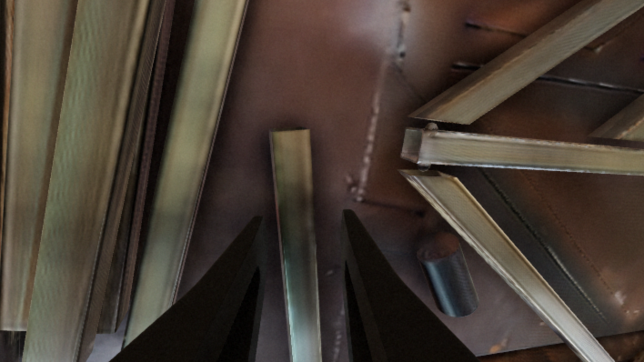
What's the camera's distance to the spot at (141,203) in inches? Round it. Say it as you would aloud. Answer: Three inches.
Is it the case that the short shiny dark cylinder at (457,287) lies farther from the camera than the pale tan bar at (109,11)? Reply YES or NO. Answer: YES.
What's the straight distance from the pale tan bar at (109,11) over to the spot at (222,93) in inches? Round it. Say it as you would aloud. Answer: One inch.
The spot at (137,296) — depth in inches? Round it. Say it as you would aloud. Answer: Three inches.
Report the point-to-point distance between the short shiny dark cylinder at (457,287) and the spot at (75,5). (Unit: inches) Round it. Say it as you would aloud. Answer: Six inches.
